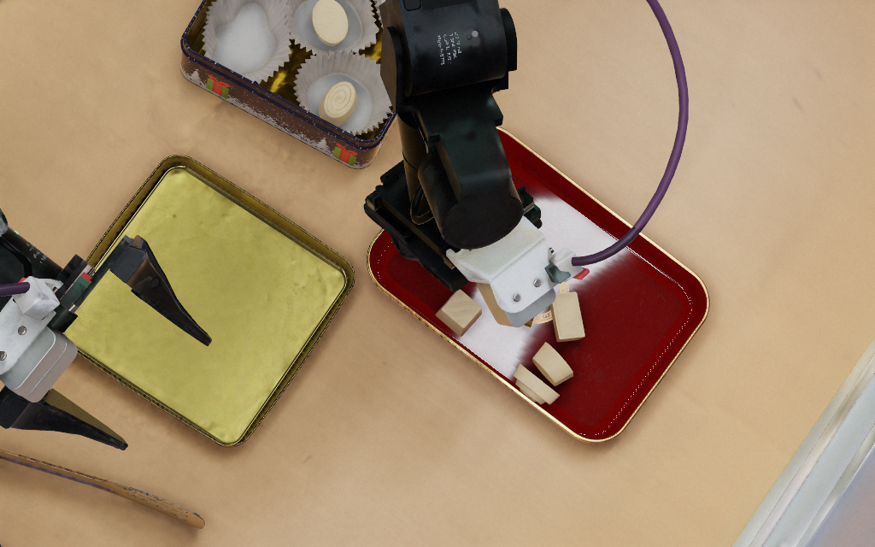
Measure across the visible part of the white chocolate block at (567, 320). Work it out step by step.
True span ≈ 3.8 cm
Edges: (562, 293), (571, 340)
Span in pixels = √((571 − 562)² + (340 − 293)²) = 48 px
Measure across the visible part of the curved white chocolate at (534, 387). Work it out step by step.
True span ≈ 3.6 cm
Edges: (514, 372), (552, 402)
Span in pixels = √((552 − 514)² + (402 − 372)²) = 48 px
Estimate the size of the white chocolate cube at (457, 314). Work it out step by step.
True span ≈ 2.8 cm
Edges: (447, 326), (471, 299)
Span in pixels = √((471 − 447)² + (326 − 299)²) = 36 px
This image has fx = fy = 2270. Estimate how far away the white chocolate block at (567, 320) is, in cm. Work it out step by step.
Distance = focal length × true span / span in pixels = 2270 × 3.8 / 48 = 179.7 cm
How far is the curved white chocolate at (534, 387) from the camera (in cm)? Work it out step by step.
Distance = focal length × true span / span in pixels = 2270 × 3.6 / 48 = 170.2 cm
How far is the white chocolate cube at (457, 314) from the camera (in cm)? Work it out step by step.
Distance = focal length × true span / span in pixels = 2270 × 2.8 / 36 = 176.6 cm
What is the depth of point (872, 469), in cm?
170.7
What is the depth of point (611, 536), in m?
1.706
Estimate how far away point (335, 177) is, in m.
1.760
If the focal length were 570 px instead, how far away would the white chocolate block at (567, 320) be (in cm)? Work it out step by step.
Distance = focal length × true span / span in pixels = 570 × 3.8 / 48 = 45.1 cm
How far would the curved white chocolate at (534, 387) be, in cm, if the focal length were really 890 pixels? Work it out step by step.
Distance = focal length × true span / span in pixels = 890 × 3.6 / 48 = 66.8 cm
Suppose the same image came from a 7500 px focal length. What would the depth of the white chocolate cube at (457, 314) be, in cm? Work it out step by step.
Distance = focal length × true span / span in pixels = 7500 × 2.8 / 36 = 583.3 cm
